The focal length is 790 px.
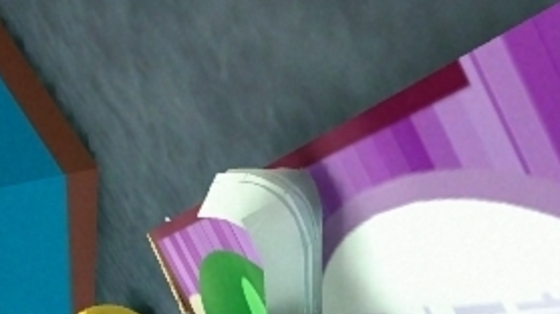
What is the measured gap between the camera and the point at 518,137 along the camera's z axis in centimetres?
7.2

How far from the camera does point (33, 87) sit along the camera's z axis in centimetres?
33.3

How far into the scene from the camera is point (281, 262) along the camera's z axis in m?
0.10

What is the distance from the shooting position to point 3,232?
0.33m

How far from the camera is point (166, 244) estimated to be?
0.553ft

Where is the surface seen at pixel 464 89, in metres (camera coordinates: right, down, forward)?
(0.018, -0.006, 0.076)

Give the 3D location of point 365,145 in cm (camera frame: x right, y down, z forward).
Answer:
(1.0, -0.1, 9.3)

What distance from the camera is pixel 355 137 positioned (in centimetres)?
9.4

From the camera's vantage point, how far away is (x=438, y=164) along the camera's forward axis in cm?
8.3

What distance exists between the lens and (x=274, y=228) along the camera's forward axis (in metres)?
0.10

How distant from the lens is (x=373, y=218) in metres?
0.10

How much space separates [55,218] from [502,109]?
0.962 feet

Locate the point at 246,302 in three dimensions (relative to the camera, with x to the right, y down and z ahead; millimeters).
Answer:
(-6, 27, 145)
